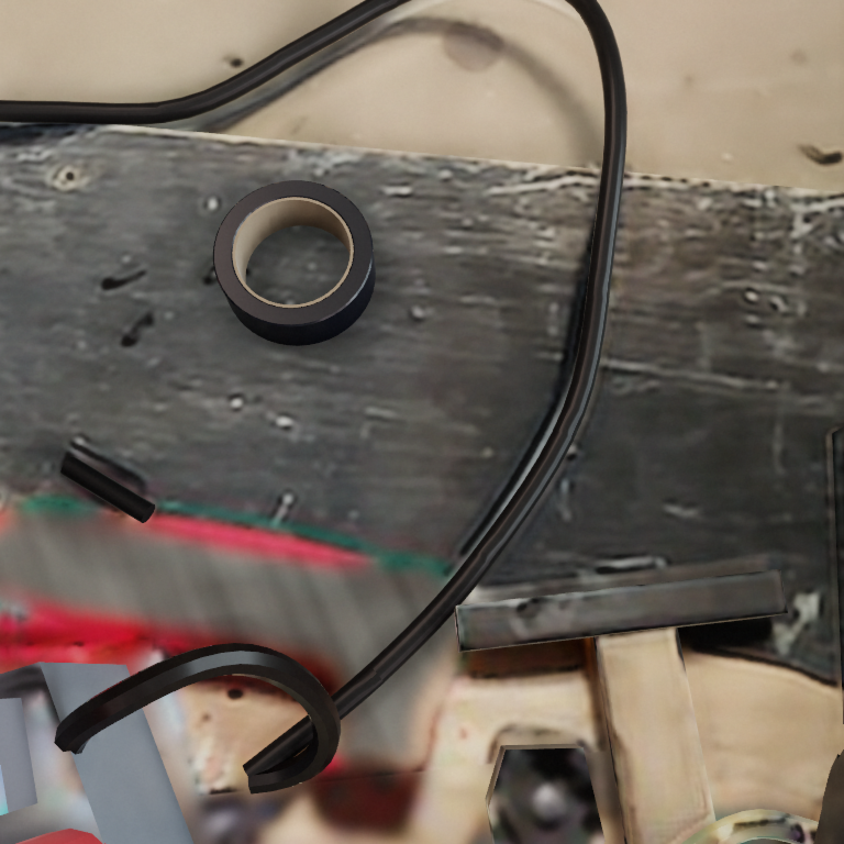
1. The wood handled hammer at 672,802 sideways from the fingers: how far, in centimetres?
6.7 centimetres to the right, roughly.
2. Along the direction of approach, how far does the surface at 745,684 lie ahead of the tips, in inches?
4.9 inches in the pointing direction.
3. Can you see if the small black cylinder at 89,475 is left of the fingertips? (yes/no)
yes
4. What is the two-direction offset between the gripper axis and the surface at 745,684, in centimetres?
Aligning the claw with the surface at 745,684 in the tool frame takes 9.4 centimetres to the right and 12.5 centimetres down.
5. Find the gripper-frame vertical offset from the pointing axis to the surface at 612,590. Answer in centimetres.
The up/down move of the end effector in its own frame that lines it up with the surface at 612,590 is 9.2 centimetres down.
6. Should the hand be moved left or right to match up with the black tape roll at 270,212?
Left, I think.
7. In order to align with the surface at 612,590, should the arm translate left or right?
Easy: right.
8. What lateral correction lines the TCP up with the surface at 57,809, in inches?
Best guess: 2.9 inches to the left.
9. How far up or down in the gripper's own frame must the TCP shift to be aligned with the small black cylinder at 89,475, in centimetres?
The up/down move of the end effector in its own frame that lines it up with the small black cylinder at 89,475 is 8.0 centimetres down.
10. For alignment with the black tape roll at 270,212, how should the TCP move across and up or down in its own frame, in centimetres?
Go 4.3 centimetres to the left and 1.8 centimetres down.
